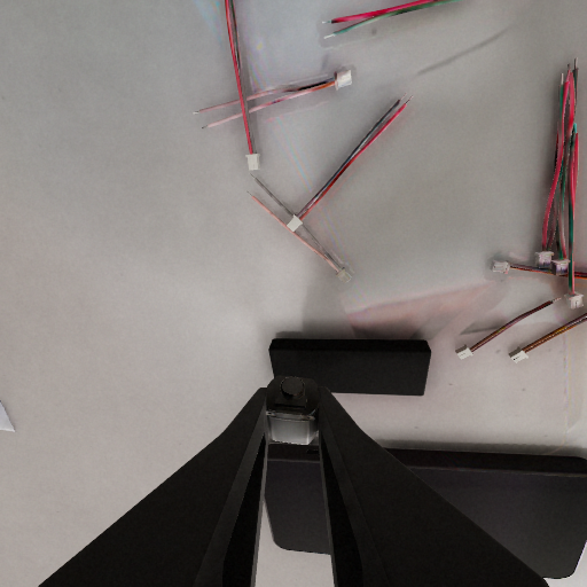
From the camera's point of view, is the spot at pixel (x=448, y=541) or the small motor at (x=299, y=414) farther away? small motor at (x=299, y=414)
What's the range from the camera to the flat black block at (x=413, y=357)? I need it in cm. 12.5
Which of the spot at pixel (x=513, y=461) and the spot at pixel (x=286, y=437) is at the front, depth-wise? spot at pixel (x=286, y=437)
